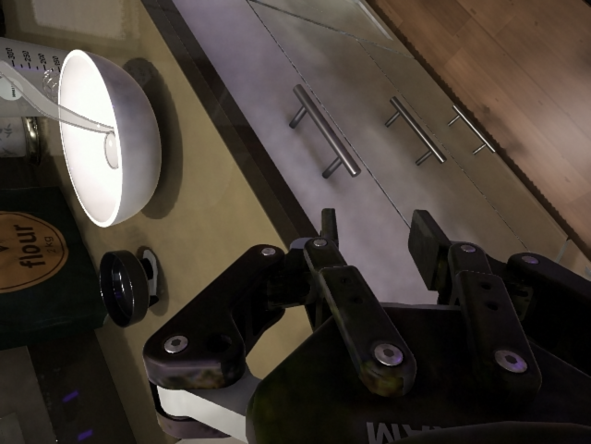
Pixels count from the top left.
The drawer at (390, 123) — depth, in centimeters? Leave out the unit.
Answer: 54.0
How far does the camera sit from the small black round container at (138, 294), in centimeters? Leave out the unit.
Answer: 38.6
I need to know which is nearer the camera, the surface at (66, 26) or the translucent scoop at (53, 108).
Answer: translucent scoop at (53, 108)
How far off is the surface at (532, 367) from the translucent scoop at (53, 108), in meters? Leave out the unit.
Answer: 0.394
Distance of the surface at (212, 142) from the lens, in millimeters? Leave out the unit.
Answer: 297
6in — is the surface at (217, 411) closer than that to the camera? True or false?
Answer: true
